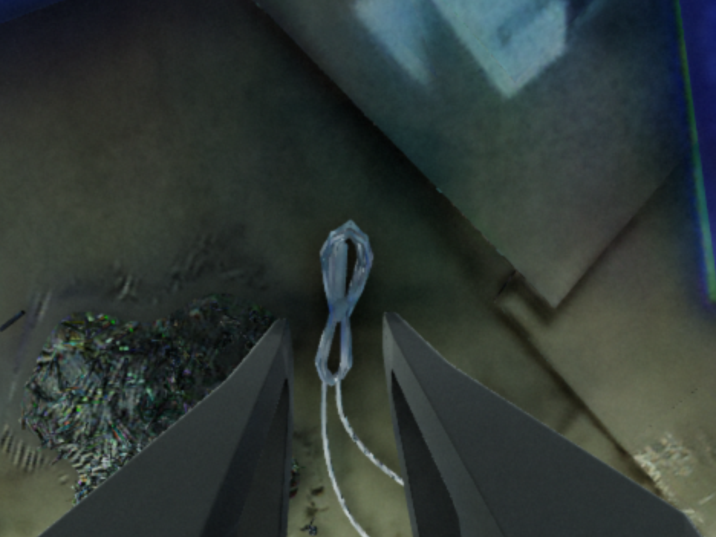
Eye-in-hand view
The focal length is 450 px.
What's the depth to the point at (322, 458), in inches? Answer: 6.3 in.
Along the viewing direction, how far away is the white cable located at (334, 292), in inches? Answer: 5.4 in.
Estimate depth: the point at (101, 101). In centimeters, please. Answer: 12.2 cm.
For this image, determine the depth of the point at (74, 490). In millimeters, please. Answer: 156 mm.
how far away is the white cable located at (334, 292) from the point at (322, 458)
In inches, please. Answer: 2.5 in.
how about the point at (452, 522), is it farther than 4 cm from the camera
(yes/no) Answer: Yes.
